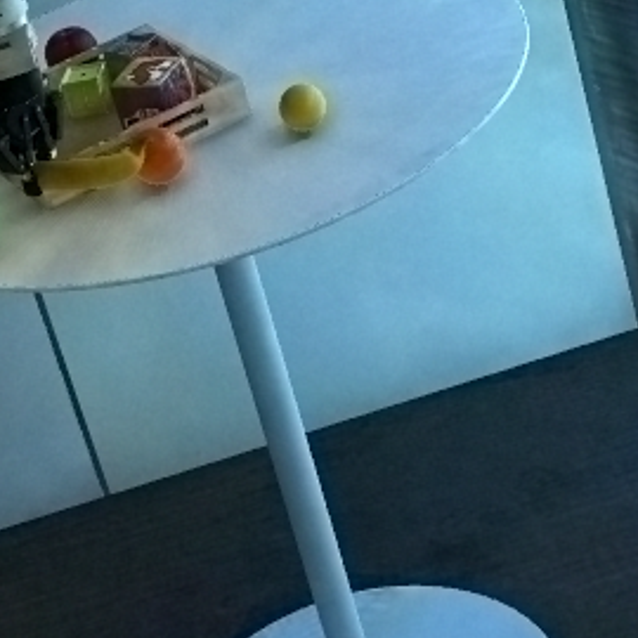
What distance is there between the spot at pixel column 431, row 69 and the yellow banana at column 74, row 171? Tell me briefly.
Approximately 0.52 m.
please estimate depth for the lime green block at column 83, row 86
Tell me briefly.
3.42 m or so.
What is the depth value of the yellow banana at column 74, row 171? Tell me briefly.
Depth: 3.07 m.
